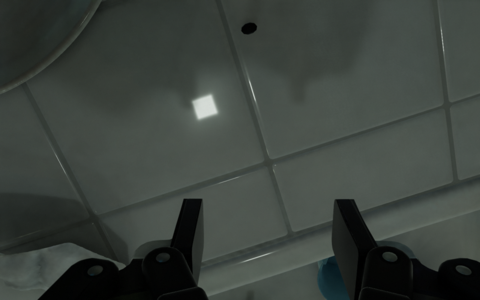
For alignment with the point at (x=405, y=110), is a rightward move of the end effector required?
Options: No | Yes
Yes
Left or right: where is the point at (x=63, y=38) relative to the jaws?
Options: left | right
left
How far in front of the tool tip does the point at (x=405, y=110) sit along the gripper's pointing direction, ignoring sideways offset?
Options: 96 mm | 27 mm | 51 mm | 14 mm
96 mm
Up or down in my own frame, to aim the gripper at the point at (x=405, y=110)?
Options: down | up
up
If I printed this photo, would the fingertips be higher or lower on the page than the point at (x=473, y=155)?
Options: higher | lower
lower
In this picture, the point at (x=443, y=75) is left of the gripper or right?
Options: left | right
right
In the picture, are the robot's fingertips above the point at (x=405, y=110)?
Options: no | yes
no
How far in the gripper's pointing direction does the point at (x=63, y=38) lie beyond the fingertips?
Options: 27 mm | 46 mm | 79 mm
46 mm
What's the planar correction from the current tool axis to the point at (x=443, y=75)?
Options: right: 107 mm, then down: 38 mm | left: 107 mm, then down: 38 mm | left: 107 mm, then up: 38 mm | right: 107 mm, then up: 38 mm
right: 107 mm, then up: 38 mm
